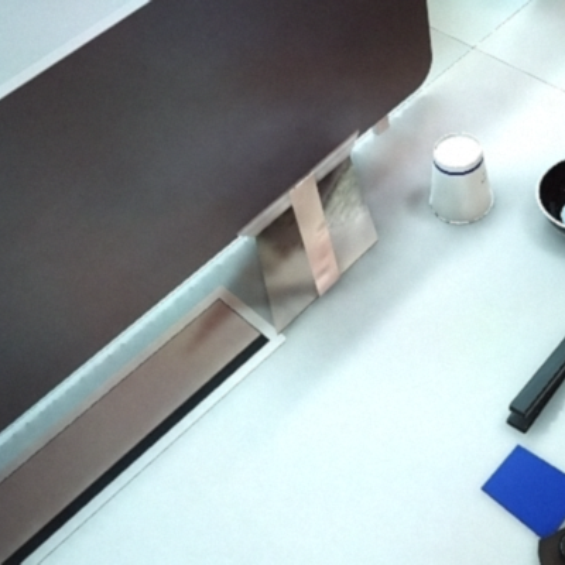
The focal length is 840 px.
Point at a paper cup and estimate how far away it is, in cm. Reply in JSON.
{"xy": [461, 198], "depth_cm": 96.5}
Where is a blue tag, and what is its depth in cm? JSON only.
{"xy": [530, 489], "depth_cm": 78.8}
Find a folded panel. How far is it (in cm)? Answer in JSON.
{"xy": [319, 215], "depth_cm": 87.0}
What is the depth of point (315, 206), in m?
0.857
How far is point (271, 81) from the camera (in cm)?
90.4
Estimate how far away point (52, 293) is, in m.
0.832
